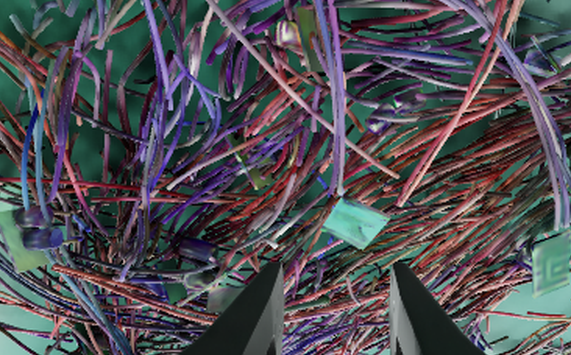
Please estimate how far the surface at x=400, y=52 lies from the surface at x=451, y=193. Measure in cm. The surface at x=400, y=52 and the surface at x=451, y=193 are 7.5 cm apart.
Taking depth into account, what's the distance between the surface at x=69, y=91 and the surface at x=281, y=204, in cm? A straight line from the surface at x=69, y=91 to the surface at x=281, y=204 would be 7.2 cm long.
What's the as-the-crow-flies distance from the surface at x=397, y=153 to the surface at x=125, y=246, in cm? The direct distance between the surface at x=397, y=153 and the surface at x=125, y=246 works out to 10.6 cm.
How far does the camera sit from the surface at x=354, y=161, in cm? Along the camera's viewing axis, the surface at x=354, y=161 is 17.5 cm out.
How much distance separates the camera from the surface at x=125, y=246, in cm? The surface at x=125, y=246 sits 21.1 cm from the camera.
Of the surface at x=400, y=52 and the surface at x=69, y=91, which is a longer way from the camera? Between the surface at x=400, y=52 and the surface at x=69, y=91, the one lying at greater depth is the surface at x=69, y=91.
